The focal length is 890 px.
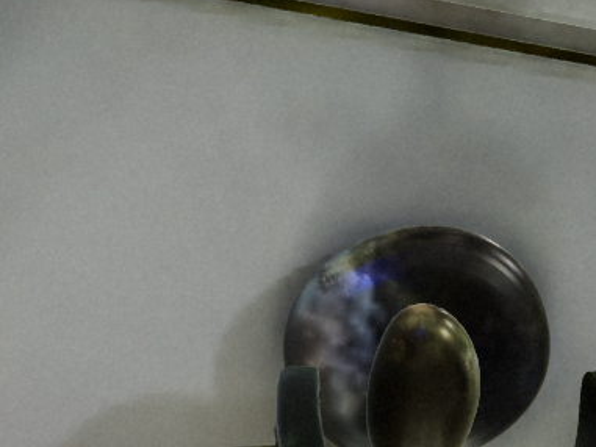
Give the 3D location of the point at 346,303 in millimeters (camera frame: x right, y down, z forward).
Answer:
(10, 16, 175)

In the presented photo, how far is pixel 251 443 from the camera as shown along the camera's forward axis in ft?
0.64

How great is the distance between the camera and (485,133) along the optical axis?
17.8 centimetres

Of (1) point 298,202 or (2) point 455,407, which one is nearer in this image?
(2) point 455,407

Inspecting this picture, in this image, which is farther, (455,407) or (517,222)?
(517,222)

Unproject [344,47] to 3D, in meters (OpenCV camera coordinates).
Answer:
(0.009, -0.034, 0.174)

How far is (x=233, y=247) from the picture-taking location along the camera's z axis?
0.18 m

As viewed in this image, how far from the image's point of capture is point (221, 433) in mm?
195

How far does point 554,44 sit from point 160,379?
107 millimetres

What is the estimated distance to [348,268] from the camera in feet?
0.58

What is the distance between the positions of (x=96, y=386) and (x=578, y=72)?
0.391 feet

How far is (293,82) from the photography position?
0.576ft

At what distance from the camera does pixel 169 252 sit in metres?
0.18

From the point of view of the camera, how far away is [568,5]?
0.16 meters

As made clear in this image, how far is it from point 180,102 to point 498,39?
64mm

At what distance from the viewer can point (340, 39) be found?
173mm

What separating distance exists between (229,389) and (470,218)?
0.06 m

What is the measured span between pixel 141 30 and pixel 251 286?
5.6 centimetres

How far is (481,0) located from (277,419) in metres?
0.08

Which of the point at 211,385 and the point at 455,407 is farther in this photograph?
the point at 211,385

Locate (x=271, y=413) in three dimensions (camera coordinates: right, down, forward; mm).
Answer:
(-6, 41, 194)
